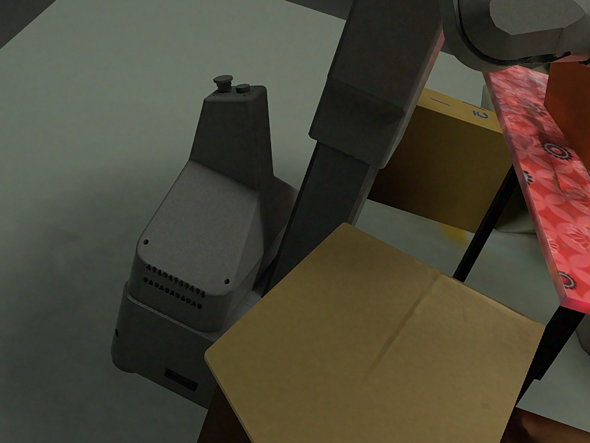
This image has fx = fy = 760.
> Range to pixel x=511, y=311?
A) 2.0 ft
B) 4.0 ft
B
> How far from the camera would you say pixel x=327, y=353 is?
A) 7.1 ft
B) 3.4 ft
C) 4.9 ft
B
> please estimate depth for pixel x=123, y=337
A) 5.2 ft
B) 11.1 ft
A
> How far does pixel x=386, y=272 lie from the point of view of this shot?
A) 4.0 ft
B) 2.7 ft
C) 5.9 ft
A
